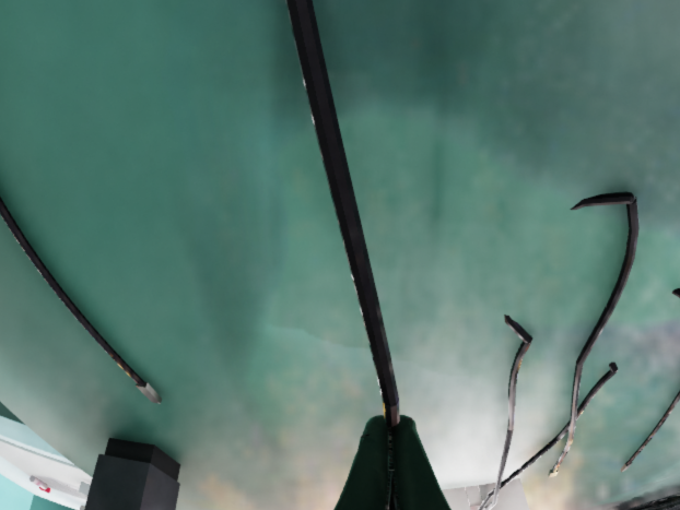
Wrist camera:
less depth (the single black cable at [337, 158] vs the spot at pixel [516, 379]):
The single black cable at [337, 158].
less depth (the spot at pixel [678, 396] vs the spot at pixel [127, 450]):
The spot at pixel [678, 396].
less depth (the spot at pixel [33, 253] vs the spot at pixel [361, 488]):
The spot at pixel [361, 488].
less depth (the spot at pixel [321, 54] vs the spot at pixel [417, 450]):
The spot at pixel [321, 54].
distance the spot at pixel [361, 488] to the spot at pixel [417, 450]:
0.016 meters.
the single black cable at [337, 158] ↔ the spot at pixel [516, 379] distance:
0.142 meters.
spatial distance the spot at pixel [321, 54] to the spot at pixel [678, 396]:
0.252 meters.
